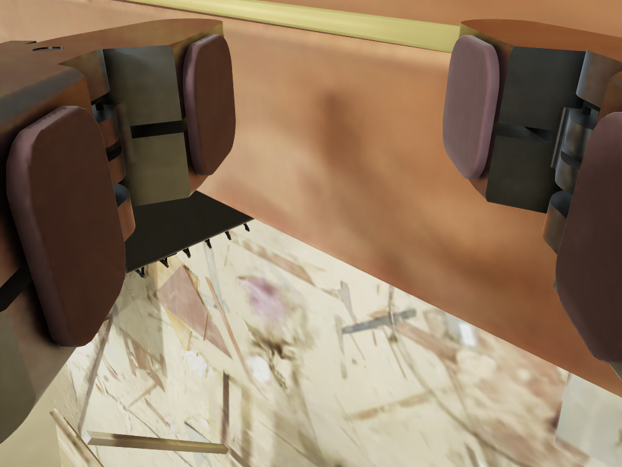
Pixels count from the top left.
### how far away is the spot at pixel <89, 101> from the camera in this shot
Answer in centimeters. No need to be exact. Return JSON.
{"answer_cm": 7}

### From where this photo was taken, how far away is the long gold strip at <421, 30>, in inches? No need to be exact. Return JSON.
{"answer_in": 8}

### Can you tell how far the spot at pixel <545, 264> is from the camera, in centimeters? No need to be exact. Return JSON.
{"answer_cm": 19}

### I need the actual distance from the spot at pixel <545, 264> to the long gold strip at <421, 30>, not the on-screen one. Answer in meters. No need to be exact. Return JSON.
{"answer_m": 0.10}

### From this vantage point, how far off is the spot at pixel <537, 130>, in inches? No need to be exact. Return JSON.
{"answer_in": 4}

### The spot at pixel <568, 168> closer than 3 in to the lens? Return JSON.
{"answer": false}

